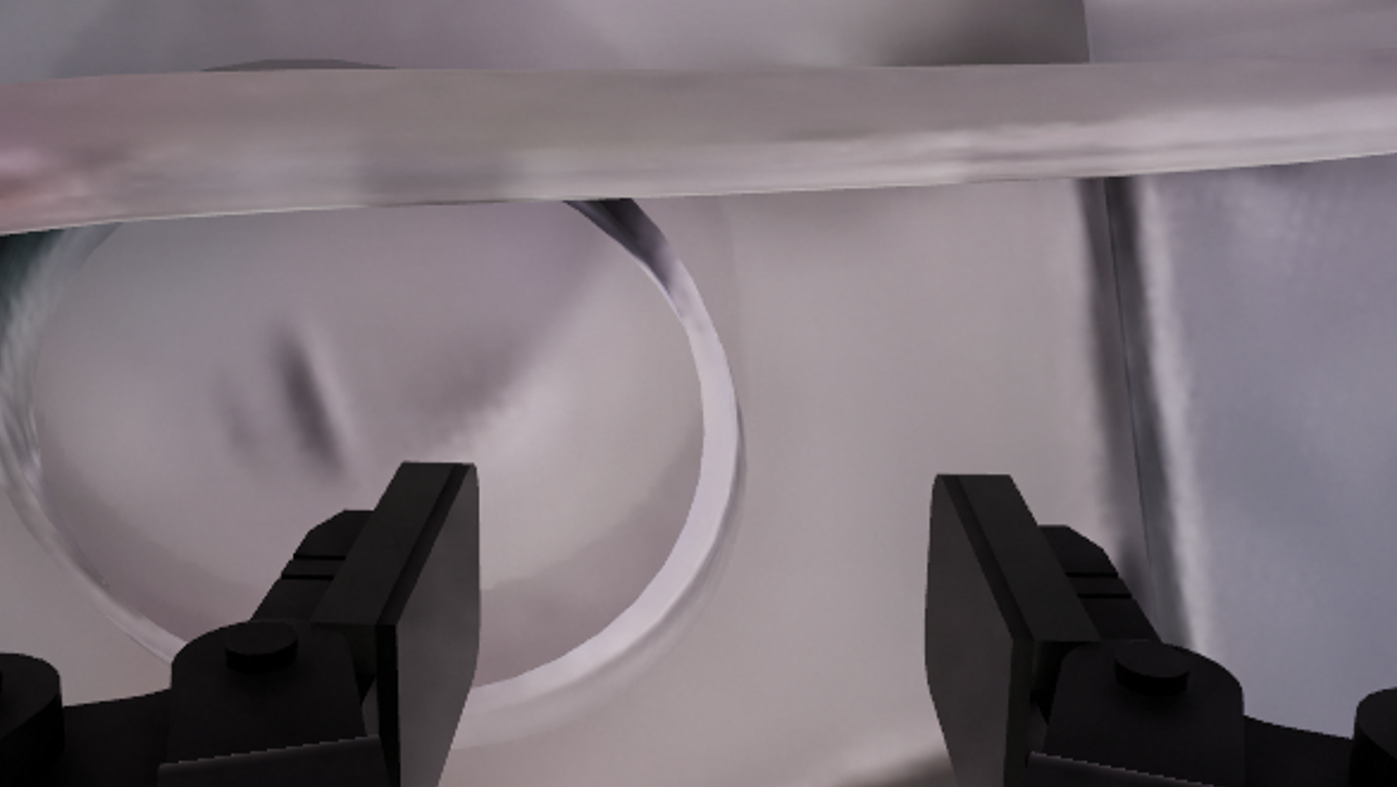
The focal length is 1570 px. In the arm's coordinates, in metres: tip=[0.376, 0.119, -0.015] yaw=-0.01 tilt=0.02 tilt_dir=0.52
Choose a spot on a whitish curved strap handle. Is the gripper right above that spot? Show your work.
Whitish curved strap handle: pixel (113, 127)
Where the gripper would land: (701, 476)
Error right in the picture ≈ -0.056 m
Error up in the picture ≈ 0.041 m
Picture right, in the arm's axes = (cos(yaw), sin(yaw)) = (cos(-0.01), sin(-0.01)) = (1.000, -0.010)
Picture up, in the arm's axes = (-sin(yaw), cos(yaw)) = (0.010, 1.000)
Move = error right * picture right + error up * picture up = -0.056 * (1.000, -0.010) + 0.041 * (0.010, 1.000) = (-0.056, 0.042) m
Target = tip + move = (0.376, 0.119) + (-0.056, 0.042) = (0.320, 0.161) m
Length of the move = sqrt((-0.056)^2 + 0.042^2) = 0.070 m
Lined up (within 0.02 m)? 0.070 >= 0.02, so no
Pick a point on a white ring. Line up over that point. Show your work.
White ring: pixel (625, 642)
Where the gripper would land: (701, 476)
Error right in the picture ≈ -0.009 m
Error up in the picture ≈ -0.021 m
Picture right, in the arm's axes = (cos(yaw), sin(yaw)) = (cos(-0.01), sin(-0.01)) = (1.000, -0.010)
Picture up, in the arm's axes = (-sin(yaw), cos(yaw)) = (0.010, 1.000)
Move = error right * picture right + error up * picture up = -0.009 * (1.000, -0.010) + (-0.021) * (0.010, 1.000) = (-0.009, -0.021) m
Target = tip + move = (0.376, 0.119) + (-0.009, -0.021) = (0.367, 0.098) m
Length of the move = sqrt((-0.009)^2 + (-0.021)^2) = 0.023 m
Lined up already (within 0.02 m)? 0.023 >= 0.02, so no
